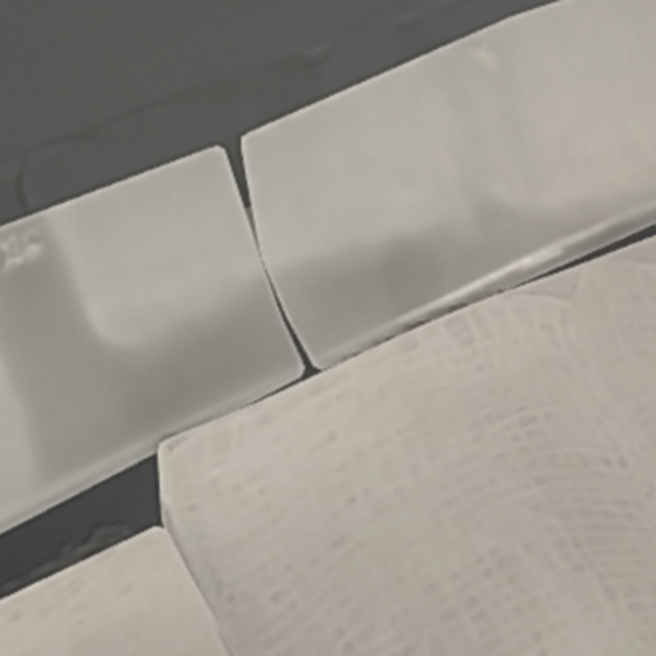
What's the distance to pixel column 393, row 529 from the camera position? Maybe 7.0 in.
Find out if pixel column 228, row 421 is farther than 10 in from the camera nope
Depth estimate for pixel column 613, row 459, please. The camera is 7.4 in from pixel column 613, row 459.
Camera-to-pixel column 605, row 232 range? Maybe 7.8 in.
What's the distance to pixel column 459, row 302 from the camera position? Estimated at 7.4 in.
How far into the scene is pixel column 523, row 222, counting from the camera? 7.7 in.
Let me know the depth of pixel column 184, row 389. Maybe 6.9 in.
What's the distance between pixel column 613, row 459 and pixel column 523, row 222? Around 1.3 in.
